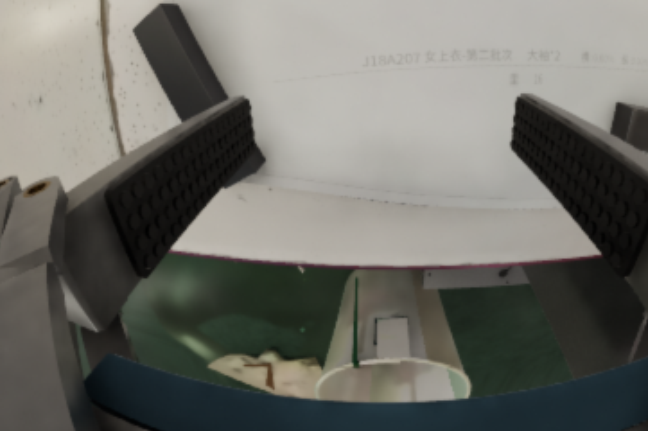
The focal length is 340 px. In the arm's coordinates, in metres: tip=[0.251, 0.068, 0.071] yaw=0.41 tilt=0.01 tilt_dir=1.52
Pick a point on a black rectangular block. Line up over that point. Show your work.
Black rectangular block: at (164, 58)
Spot straight below the gripper: (381, 73)
Offset right in the picture ≈ -0.161 m
Offset up in the picture ≈ 0.026 m
Picture right, in the arm's axes = (cos(yaw), sin(yaw)) = (cos(0.41), sin(0.41)) = (0.917, 0.399)
Picture up, in the arm's axes = (-sin(yaw), cos(yaw)) = (-0.399, 0.917)
Move = offset right × picture right + offset up × picture up = -0.161 × (0.917, 0.399) + 0.026 × (-0.399, 0.917) = (-0.158, -0.040) m
Target = tip + move = (0.251, 0.068) + (-0.158, -0.040) = (0.093, 0.028) m
Distance to move = √((-0.158)² + (-0.040)²) = 0.163 m
Lined up already (within 0.02 m)? 0.163 ≥ 0.02, so no
